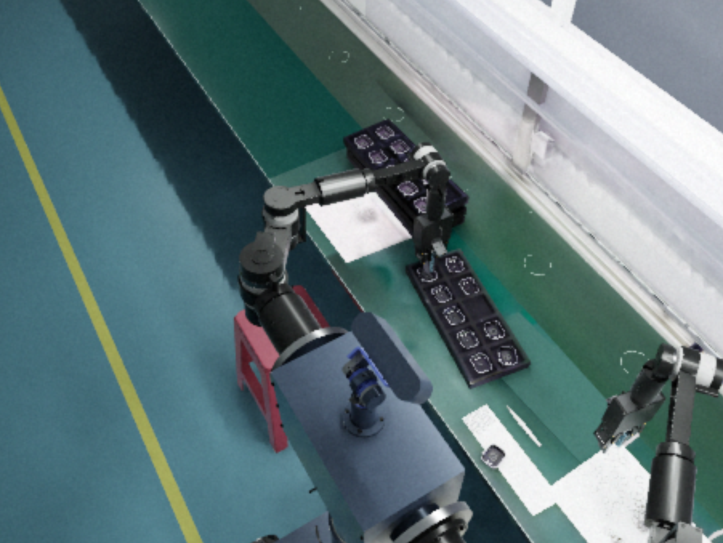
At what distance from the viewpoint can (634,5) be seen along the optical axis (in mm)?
2677

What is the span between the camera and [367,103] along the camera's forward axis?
8.011ft

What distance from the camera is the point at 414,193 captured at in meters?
2.005

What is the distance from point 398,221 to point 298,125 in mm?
542

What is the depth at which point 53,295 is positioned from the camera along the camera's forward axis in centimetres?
286.7

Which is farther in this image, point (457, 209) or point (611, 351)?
point (457, 209)

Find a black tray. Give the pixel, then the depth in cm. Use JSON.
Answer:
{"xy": [481, 306], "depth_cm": 190.4}

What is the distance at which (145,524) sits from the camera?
2.305 m

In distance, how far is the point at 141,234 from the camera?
306.1cm

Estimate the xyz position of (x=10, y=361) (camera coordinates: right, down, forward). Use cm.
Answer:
(-131.4, 33.2, 268.3)

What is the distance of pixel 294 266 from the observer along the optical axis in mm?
2945

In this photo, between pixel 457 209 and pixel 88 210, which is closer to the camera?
pixel 457 209

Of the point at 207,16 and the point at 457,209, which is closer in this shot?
the point at 457,209

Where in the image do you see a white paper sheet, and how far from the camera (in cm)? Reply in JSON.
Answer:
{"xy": [571, 490], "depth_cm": 159.8}

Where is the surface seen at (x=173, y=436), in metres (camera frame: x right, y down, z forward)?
(-0.652, 0.571, 2.490)

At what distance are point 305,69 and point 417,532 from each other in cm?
191.7

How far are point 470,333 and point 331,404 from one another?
782mm

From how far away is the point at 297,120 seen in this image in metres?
2.387

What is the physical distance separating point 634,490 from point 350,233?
1.011 m
